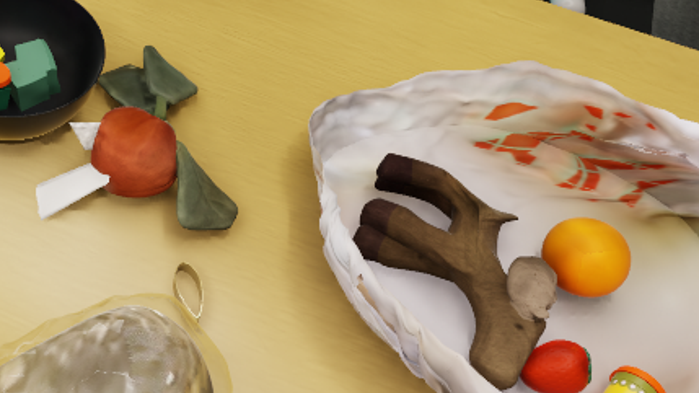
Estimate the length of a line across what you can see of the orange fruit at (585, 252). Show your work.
Real size ≈ 6.7 cm
Edge pixels: (585, 216), (585, 296)
Size in pixels = 296 - 216 = 80 px
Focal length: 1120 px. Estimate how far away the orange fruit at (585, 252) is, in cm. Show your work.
Distance from the camera = focal length × real size / size in pixels = 1120 × 6.7 / 80 = 93.8 cm
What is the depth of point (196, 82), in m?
1.08
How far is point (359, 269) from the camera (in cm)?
85.2
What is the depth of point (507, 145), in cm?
106.9
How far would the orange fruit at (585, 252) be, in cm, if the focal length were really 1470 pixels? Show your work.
Distance from the camera = focal length × real size / size in pixels = 1470 × 6.7 / 80 = 123.1 cm
